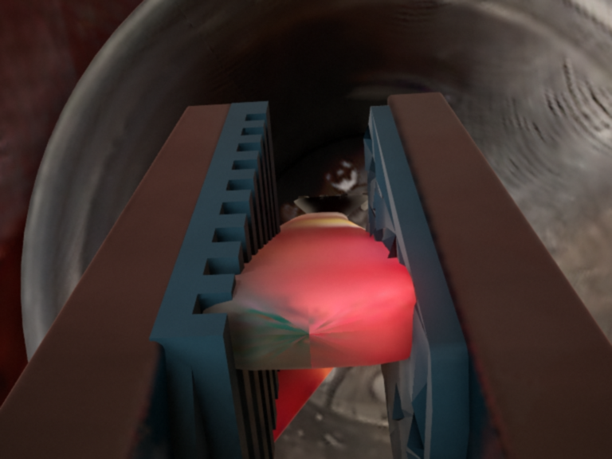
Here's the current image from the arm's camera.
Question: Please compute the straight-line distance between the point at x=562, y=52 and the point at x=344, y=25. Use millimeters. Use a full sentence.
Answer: The vector from the point at x=562, y=52 to the point at x=344, y=25 has a length of 52 millimeters.

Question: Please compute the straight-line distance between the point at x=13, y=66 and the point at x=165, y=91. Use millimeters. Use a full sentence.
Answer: The vector from the point at x=13, y=66 to the point at x=165, y=91 has a length of 32 millimeters.

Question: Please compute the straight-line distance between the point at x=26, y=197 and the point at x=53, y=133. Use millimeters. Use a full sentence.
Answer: The vector from the point at x=26, y=197 to the point at x=53, y=133 has a length of 15 millimeters.

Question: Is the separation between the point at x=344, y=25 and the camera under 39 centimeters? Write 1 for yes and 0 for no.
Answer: 1

